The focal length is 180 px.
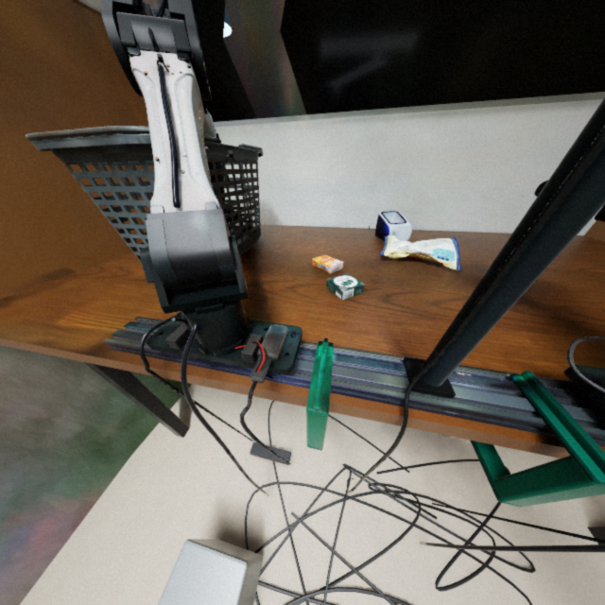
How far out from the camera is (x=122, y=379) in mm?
537

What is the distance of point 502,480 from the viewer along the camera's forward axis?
20.9 cm

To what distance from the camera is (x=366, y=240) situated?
689 mm

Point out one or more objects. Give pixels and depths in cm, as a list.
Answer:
- grey plastic basket (95, 153): 30.0 cm

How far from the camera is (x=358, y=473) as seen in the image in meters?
0.692

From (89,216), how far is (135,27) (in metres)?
0.556

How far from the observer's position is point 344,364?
238mm

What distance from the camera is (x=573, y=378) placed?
19.2 cm

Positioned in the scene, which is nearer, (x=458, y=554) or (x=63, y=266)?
(x=63, y=266)

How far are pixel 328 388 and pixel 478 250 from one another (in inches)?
28.45

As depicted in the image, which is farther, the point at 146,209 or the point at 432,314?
the point at 146,209

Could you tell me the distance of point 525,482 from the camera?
18.6cm

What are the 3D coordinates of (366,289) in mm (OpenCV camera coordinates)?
(148, -30, 411)

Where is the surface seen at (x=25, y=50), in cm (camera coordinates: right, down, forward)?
(-61.6, -55.9, 39.4)

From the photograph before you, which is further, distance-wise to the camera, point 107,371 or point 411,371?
point 107,371

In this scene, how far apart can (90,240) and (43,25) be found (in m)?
0.474

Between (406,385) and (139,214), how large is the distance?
0.554 m

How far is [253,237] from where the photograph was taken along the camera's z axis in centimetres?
62.1
